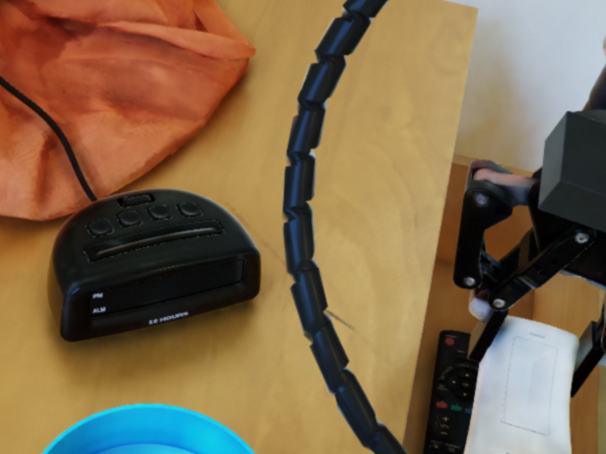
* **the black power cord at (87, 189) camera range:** 58.3 centimeters
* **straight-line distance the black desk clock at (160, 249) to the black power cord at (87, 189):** 8.8 centimeters
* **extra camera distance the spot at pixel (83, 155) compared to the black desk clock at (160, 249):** 8.3 centimeters
